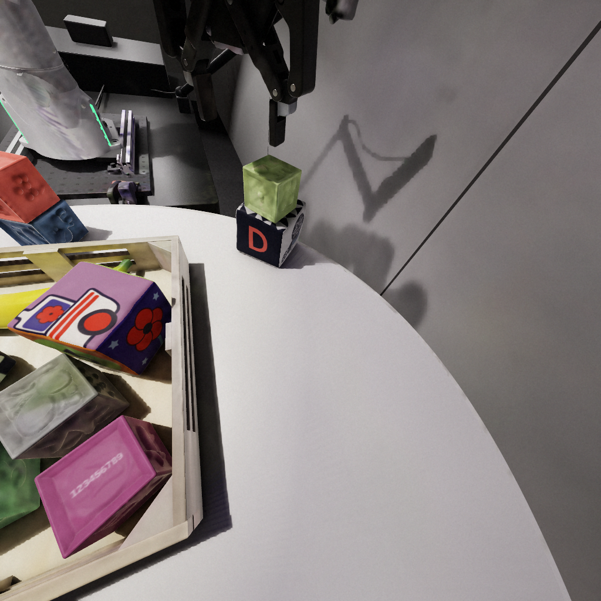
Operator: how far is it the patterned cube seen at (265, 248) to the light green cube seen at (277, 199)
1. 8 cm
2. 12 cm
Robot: 1. 8 cm
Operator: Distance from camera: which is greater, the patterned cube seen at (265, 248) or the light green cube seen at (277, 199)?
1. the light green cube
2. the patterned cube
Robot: 2. the patterned cube
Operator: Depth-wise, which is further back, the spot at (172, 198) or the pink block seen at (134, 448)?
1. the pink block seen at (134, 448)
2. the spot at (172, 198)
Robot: 2. the spot at (172, 198)
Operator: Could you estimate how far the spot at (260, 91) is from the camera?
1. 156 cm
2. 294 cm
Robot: 1. 156 cm
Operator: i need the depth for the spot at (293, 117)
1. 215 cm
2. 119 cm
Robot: 2. 119 cm
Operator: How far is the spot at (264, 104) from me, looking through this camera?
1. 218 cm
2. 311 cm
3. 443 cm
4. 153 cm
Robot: 4. 153 cm
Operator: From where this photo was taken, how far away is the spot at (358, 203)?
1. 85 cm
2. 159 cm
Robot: 1. 85 cm
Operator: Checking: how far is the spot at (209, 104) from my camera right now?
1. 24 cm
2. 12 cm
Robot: 1. 24 cm
